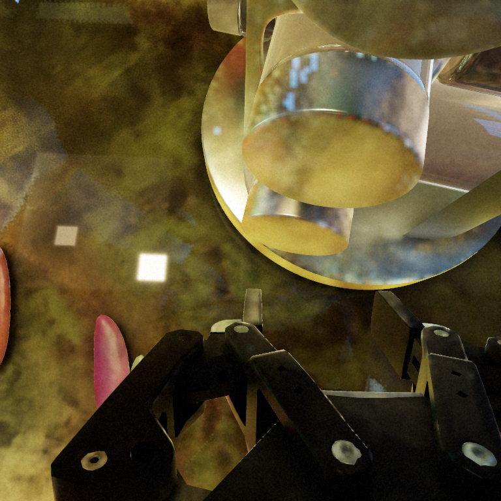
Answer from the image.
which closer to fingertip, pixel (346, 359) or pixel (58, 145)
pixel (346, 359)
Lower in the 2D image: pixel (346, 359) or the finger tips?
pixel (346, 359)
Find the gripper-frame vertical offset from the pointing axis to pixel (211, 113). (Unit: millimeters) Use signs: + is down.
-94
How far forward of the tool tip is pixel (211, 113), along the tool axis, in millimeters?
64
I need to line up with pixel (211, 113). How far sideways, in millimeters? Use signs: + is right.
-54
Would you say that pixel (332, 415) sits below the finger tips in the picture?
yes
